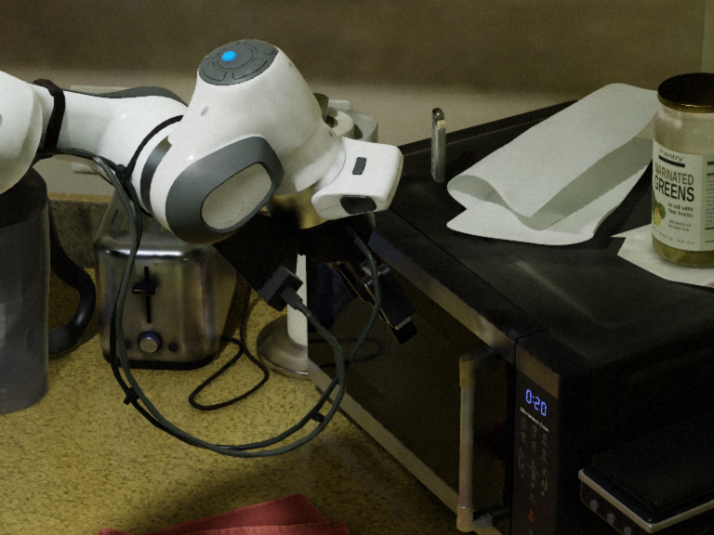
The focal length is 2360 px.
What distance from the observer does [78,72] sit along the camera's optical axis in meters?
2.908

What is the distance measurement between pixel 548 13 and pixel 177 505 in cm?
73.5

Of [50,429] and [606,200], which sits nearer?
[606,200]

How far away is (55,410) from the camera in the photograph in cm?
273.1

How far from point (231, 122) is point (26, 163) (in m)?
0.199

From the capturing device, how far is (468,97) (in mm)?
2850

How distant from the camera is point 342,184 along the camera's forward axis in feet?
6.876

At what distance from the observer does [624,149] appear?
2633mm

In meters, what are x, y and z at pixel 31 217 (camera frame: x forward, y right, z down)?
(2.625, -0.363, -0.055)

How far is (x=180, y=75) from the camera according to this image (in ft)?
9.483

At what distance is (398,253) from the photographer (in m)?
2.461

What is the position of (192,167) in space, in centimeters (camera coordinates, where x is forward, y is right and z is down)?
(201.6, -14.0, -8.6)

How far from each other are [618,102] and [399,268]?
0.337 metres

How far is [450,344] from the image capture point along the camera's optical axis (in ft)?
7.923

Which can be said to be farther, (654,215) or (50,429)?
(50,429)

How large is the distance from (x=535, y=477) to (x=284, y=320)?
2.018 ft

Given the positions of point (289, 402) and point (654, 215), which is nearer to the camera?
point (654, 215)
